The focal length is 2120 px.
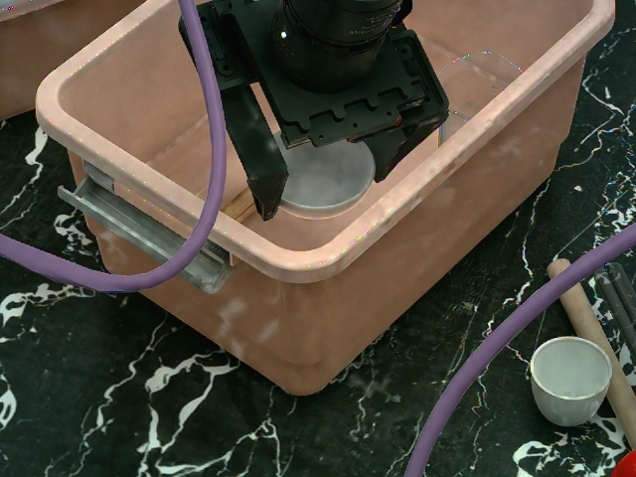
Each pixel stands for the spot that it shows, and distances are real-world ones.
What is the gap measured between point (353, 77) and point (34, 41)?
30.1cm

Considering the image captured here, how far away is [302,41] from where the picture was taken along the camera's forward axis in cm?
106.1

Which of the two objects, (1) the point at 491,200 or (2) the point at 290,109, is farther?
(1) the point at 491,200

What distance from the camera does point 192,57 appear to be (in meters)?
1.136

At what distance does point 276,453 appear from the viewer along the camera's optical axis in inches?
46.85

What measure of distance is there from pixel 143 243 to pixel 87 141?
0.239ft

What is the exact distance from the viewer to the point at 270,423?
120.4 centimetres

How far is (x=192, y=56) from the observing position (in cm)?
113.6

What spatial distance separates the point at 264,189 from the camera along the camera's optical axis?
1.126 meters

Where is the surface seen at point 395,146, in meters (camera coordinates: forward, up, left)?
(1.158, 0.050, -0.042)

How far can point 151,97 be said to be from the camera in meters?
1.257

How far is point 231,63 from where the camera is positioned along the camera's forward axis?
1.119 meters

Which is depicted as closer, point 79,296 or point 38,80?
point 79,296

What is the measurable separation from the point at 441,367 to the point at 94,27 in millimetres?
316

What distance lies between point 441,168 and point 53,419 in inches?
10.60

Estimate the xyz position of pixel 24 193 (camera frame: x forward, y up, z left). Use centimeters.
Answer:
(132.9, 2.8, 18.4)

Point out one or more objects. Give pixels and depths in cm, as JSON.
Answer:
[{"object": "small white crucible", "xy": [560, 388], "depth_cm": 121.3}]

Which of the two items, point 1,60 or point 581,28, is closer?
point 581,28
